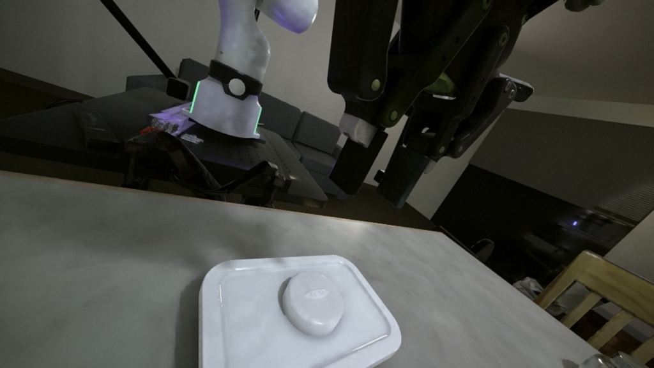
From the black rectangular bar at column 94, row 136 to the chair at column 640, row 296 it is 53.5 inches.
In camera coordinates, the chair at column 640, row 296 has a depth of 22.6 inches.
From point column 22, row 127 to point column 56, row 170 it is 55.6 inches.
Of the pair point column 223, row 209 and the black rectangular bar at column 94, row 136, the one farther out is the black rectangular bar at column 94, row 136.
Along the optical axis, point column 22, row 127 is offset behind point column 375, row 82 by 8.9 inches.
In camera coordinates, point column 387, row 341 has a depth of 6.5 inches.
